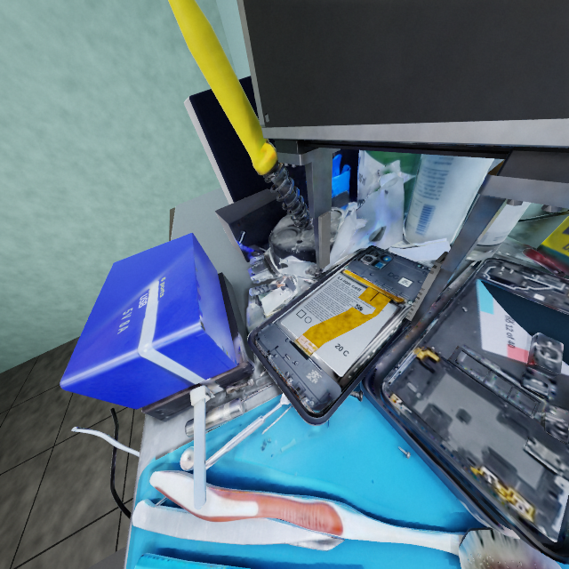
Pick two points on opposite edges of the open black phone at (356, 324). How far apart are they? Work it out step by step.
Real span ≈ 7.7 cm
Opposite edges: (323, 282), (378, 351)
Span in the image = √((378 − 323)² + (351 − 282)²) = 88 px
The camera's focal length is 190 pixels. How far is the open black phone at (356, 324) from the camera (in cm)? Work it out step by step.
Distance = focal length × real span / span in the image = 190 × 7.7 / 88 = 16.6 cm
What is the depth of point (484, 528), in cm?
8.6
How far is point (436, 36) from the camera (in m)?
0.053
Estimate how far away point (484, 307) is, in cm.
14.3
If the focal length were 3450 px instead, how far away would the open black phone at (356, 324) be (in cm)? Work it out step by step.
Distance = focal length × real span / span in the image = 3450 × 7.7 / 88 = 301.9 cm
